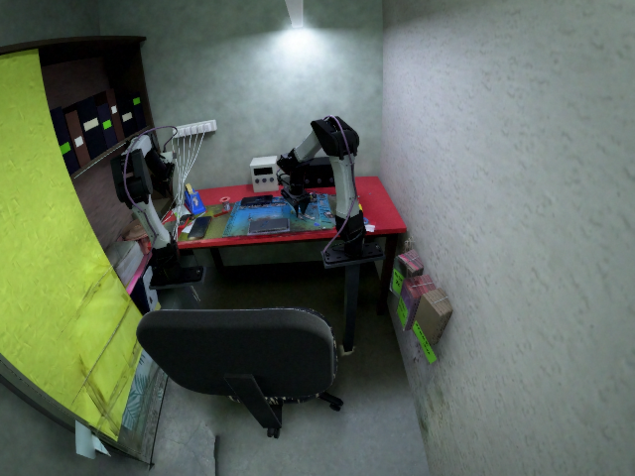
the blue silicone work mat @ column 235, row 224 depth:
45.3 in
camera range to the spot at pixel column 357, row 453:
34.3 in
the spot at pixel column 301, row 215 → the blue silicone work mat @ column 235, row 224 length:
11.2 in
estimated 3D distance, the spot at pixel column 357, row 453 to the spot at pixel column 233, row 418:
21.7 in
